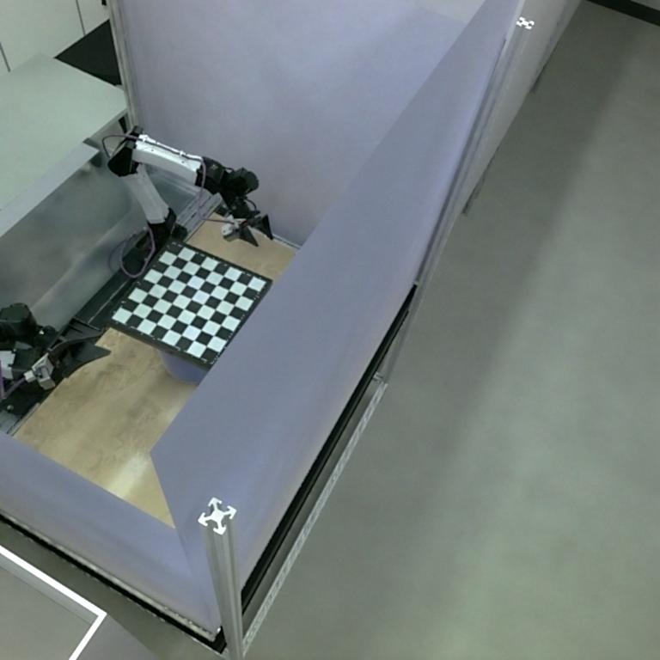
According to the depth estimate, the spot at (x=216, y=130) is 197 cm from the camera.
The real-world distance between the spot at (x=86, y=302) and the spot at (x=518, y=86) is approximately 164 cm.
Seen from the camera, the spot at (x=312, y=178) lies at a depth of 193 cm.
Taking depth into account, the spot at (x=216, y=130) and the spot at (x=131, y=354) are 75 cm apart.
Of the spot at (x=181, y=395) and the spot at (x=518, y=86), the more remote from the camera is the spot at (x=518, y=86).
